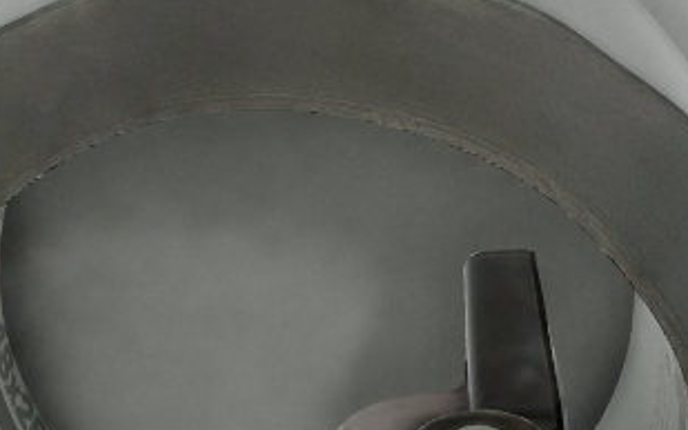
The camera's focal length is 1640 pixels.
nearer item, the surface at 640,208 vs the surface at 85,382 ... The surface at 640,208
the surface at 555,192 depth value ... 14 cm
the surface at 401,92 to the surface at 640,208 dist ... 2 cm
the surface at 535,141 camera distance ... 14 cm
depth reading for the surface at 401,92 ... 14 cm
the surface at 646,134 camera depth ... 14 cm
true distance the surface at 85,382 to the surface at 646,134 ... 9 cm
